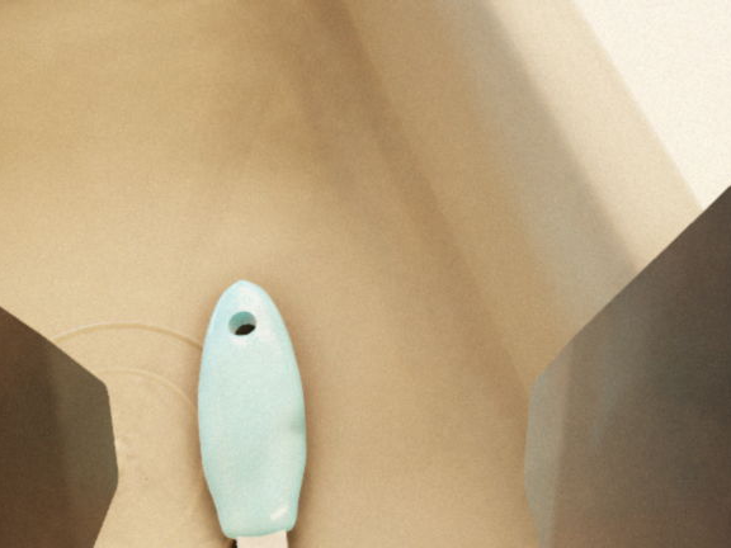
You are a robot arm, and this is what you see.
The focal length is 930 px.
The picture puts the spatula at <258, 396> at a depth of 6.8 inches.
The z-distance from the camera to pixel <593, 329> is 2.6 inches.
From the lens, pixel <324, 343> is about 7.3 inches away.
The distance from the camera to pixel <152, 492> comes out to 6.8 inches.
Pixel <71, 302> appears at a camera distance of 7.6 inches.
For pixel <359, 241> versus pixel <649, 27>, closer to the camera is pixel <649, 27>.
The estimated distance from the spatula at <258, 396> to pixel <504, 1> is 3.3 inches.
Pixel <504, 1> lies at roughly 5.2 inches from the camera.
